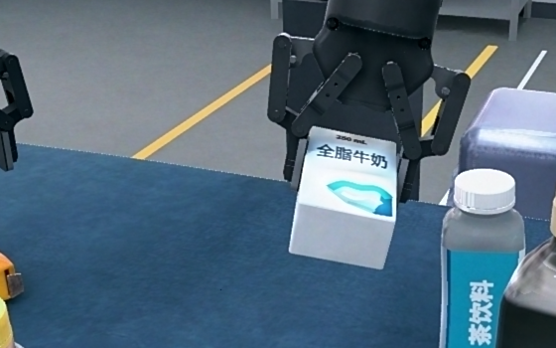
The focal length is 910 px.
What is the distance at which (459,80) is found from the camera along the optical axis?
24.09 inches

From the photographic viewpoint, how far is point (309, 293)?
2.757 feet

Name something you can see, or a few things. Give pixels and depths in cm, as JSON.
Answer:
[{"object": "white milk carton", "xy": [350, 165], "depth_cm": 62.3}]

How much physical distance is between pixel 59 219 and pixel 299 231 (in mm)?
479

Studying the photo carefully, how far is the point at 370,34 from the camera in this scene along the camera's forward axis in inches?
24.04

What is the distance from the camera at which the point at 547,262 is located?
422 mm

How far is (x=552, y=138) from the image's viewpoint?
1098 millimetres

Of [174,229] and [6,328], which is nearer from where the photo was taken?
[6,328]

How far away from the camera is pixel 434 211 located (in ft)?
3.238

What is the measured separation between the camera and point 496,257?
56.7cm

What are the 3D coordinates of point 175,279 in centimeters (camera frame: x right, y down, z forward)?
(-9.6, 10.0, 87.3)

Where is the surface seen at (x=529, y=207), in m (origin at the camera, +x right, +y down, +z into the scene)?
(0.317, 0.042, 1.126)

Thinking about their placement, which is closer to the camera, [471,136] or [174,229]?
[174,229]

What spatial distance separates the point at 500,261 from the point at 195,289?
1.195 ft

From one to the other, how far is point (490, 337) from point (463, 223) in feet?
0.267

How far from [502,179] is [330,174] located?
0.114m

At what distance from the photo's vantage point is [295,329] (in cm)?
78.7
